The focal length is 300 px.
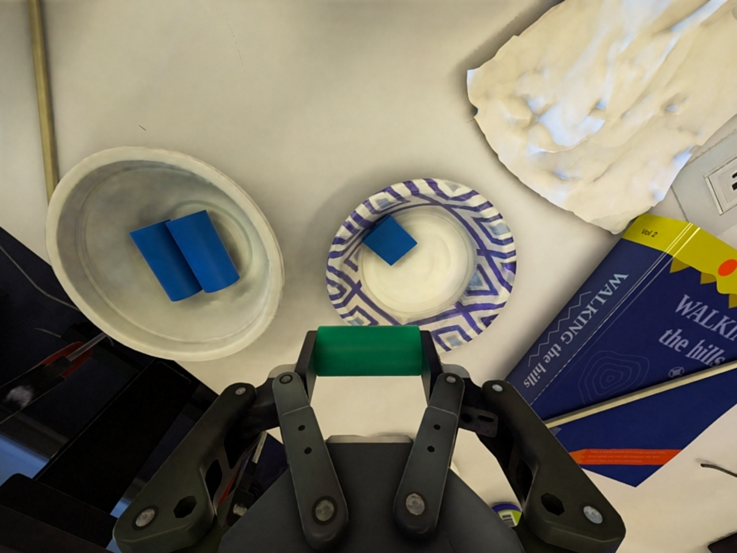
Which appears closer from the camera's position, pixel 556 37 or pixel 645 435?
pixel 556 37

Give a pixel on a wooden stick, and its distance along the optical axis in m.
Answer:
[585,411], 0.277 m

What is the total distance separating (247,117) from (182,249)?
0.359ft

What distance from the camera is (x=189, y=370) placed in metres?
0.31

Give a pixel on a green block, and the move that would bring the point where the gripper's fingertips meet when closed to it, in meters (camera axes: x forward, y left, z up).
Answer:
(405, 345), offset (-0.017, -0.020, 0.001)

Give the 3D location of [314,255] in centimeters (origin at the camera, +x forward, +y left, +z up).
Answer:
(26.5, 4.8, 1.9)

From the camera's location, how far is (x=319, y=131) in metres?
0.23

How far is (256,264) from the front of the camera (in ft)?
0.84

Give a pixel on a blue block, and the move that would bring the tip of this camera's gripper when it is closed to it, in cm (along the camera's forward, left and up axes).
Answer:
[218,272], offset (5.1, 11.7, 4.3)

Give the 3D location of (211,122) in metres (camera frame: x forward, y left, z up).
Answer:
(0.223, 0.118, 0.115)

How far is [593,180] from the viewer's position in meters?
0.23

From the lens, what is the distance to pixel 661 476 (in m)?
0.39

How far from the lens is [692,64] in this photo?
0.20 metres

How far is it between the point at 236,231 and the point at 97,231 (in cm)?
9.4

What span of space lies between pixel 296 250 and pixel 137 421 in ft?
0.94

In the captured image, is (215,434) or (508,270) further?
(508,270)

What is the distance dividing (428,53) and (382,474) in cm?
25.0

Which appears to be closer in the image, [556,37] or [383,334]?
[383,334]

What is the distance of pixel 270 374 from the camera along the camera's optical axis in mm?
142

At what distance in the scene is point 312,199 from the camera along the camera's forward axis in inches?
9.70
